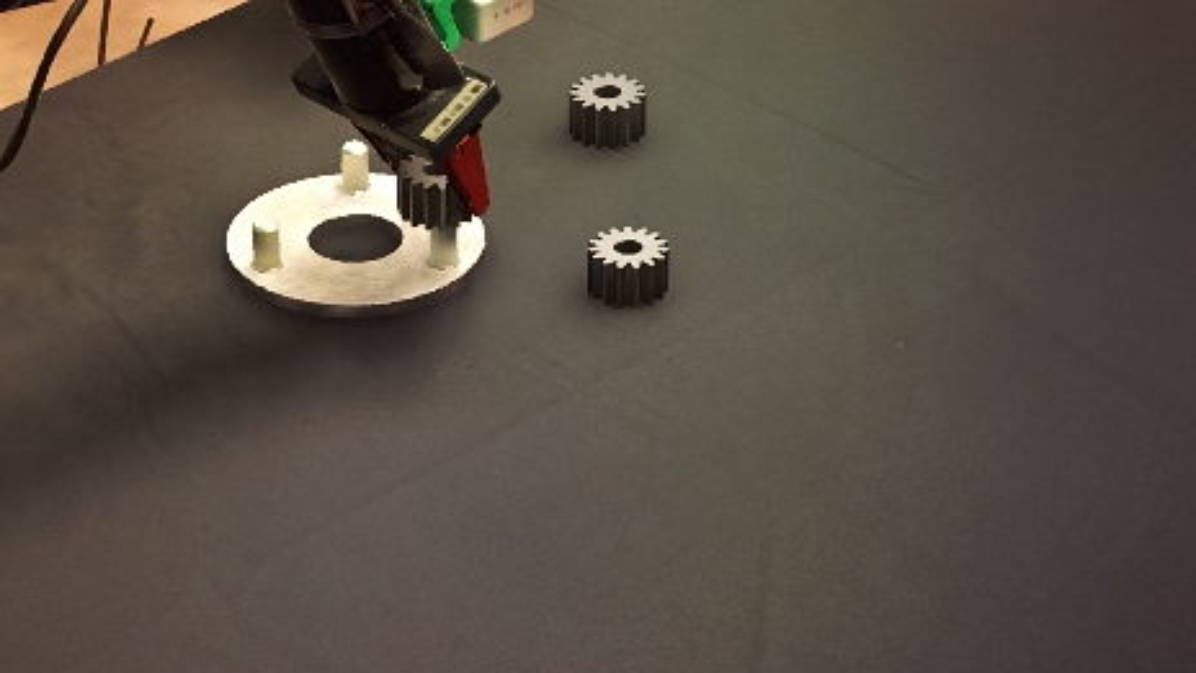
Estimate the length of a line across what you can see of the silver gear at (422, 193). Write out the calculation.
Physical size ≈ 4.5 cm
Edges: (401, 159), (445, 231)
Size in pixels = √((445 − 401)² + (231 − 159)²) = 84 px
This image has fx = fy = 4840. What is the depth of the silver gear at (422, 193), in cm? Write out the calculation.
Distance = focal length × physical size ÷ size in pixels = 4840 × 4.5 ÷ 84 = 259.3 cm
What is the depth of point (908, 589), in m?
2.302
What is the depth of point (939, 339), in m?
2.490
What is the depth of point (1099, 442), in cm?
240.5
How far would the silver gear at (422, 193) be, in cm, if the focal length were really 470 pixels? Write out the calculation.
Distance = focal length × physical size ÷ size in pixels = 470 × 4.5 ÷ 84 = 25.2 cm
